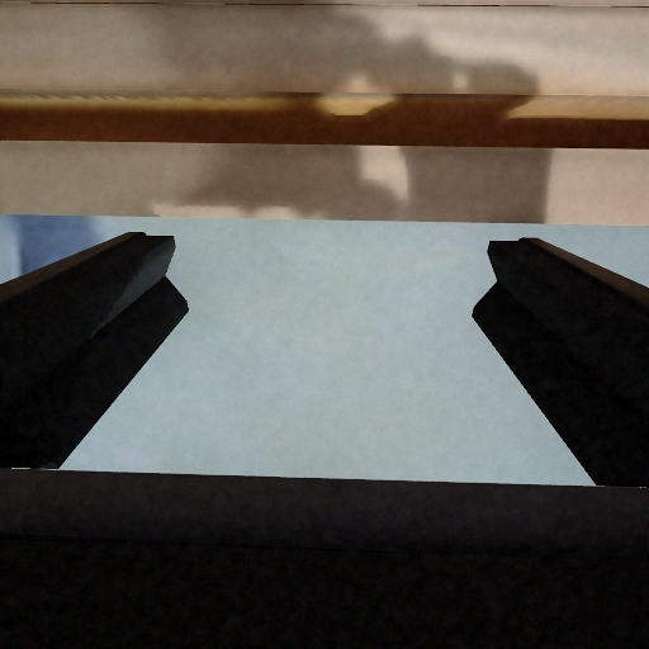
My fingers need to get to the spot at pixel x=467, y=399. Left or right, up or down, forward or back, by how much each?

Estimate: 0.064 metres right, 0.075 metres down and 0.023 metres forward.

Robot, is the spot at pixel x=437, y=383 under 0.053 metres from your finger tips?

No

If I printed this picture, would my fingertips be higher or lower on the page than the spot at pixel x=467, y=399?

In the picture, the fingertips appear higher than the spot at pixel x=467, y=399.

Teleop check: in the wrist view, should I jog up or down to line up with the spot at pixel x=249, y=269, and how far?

You need 0.020 metres down.

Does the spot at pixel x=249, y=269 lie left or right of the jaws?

Pretty sure it's left.

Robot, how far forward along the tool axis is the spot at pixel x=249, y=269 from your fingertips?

Roughly 0.044 metres ahead of the tips.

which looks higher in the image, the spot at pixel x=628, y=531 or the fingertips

In the image, the fingertips appear higher than the spot at pixel x=628, y=531.

